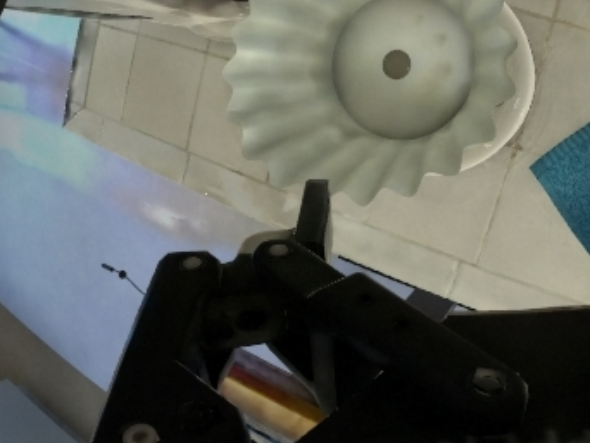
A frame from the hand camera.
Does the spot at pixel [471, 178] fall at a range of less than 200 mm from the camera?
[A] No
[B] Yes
[A]
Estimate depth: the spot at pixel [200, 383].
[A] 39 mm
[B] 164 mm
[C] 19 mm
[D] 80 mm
[D]
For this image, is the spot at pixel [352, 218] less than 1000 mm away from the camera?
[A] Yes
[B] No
[A]
